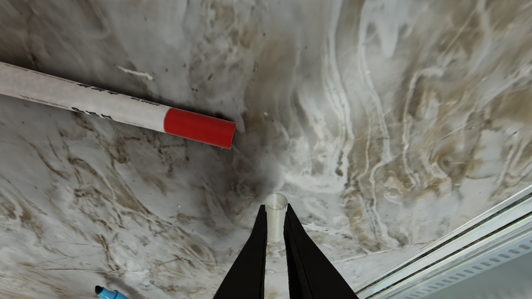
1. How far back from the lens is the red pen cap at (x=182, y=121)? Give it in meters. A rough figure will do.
0.10 meters
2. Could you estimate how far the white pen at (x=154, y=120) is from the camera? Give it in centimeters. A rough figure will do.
9 centimeters
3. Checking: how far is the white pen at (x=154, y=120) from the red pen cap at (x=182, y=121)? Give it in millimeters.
15 millimeters
